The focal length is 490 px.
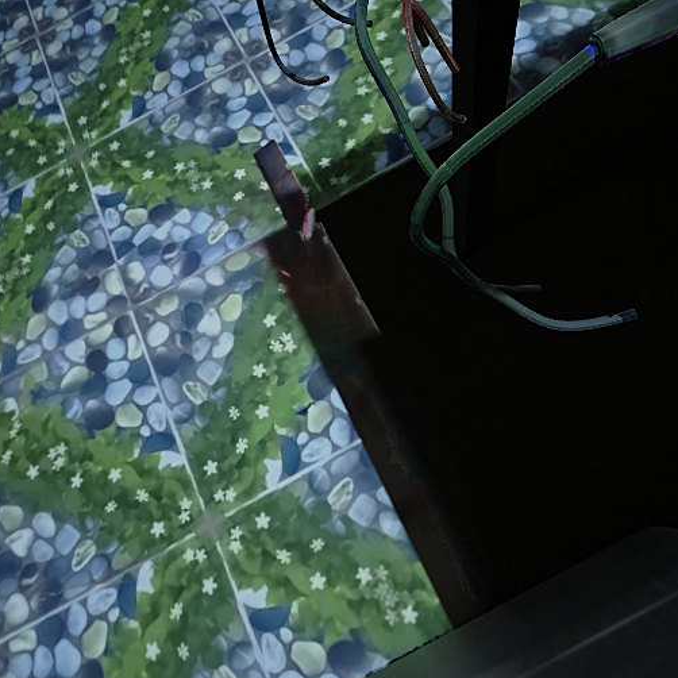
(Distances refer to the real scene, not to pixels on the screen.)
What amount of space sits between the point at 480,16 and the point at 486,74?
0.067m

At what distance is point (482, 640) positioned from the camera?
522 mm

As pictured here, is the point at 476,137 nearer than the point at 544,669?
Yes

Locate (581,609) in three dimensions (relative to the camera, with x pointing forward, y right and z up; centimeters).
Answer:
(45.8, 23.1, -25.4)

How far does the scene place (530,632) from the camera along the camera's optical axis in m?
0.472

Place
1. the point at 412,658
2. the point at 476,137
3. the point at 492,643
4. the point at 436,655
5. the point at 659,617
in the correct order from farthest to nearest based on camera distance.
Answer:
the point at 412,658
the point at 436,655
the point at 492,643
the point at 659,617
the point at 476,137

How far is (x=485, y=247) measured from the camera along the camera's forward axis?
2.599 feet

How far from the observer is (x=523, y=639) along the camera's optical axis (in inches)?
18.33

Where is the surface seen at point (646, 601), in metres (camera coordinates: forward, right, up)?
(0.425, 0.273, -0.231)

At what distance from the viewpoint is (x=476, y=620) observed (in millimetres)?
604

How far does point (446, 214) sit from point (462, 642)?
0.571m

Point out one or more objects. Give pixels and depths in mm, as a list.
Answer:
- reddish cords (418,23): 193 mm
- green cord (422,207): 104 mm

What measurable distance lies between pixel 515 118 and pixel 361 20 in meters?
0.067

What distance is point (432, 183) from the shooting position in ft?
0.329

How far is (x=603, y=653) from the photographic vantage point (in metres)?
0.420

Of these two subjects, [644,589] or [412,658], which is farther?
[412,658]

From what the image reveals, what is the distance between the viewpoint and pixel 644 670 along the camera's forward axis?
410mm

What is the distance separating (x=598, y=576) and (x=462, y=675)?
0.605 ft
